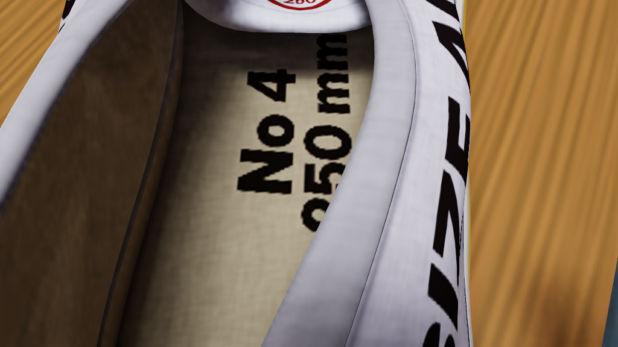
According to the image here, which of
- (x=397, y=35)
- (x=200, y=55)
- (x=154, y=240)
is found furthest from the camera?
(x=200, y=55)

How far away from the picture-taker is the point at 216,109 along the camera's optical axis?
0.109 meters

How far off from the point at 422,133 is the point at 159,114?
5.9cm

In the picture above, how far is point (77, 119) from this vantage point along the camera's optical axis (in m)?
0.075

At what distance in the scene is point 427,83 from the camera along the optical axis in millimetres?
69

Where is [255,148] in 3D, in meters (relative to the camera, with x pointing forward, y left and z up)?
(0.104, 0.011, 0.005)

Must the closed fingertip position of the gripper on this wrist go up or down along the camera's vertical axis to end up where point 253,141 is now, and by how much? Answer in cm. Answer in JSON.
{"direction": "up", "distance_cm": 2.2}

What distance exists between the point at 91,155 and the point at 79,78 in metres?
0.012

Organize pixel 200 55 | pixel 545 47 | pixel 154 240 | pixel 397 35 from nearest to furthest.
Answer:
1. pixel 397 35
2. pixel 154 240
3. pixel 200 55
4. pixel 545 47

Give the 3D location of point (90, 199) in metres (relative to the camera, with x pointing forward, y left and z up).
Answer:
(0.080, 0.034, -0.004)

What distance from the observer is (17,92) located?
135mm

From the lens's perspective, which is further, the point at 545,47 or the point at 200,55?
the point at 545,47

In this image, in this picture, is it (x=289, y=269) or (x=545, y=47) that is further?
(x=545, y=47)

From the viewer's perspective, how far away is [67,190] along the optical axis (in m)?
0.071

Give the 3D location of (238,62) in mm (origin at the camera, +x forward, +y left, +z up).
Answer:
(115, 16, 25)

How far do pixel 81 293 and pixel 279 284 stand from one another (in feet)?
0.103

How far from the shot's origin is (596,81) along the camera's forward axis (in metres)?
0.137

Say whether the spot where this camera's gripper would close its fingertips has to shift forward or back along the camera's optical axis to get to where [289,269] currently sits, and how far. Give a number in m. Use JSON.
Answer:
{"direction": "forward", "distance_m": 0.019}

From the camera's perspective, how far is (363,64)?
4.42 inches

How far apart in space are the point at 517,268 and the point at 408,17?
0.062 meters

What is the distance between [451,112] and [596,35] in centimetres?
10.5

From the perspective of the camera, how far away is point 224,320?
8.7 cm

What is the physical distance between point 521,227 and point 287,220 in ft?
0.181

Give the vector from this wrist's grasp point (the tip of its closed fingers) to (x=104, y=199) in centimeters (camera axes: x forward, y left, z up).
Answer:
(1.3, 3.4, 1.2)

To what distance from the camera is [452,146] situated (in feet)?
0.211

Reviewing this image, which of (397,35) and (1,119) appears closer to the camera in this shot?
(397,35)

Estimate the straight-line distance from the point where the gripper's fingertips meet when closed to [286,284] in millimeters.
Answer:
18
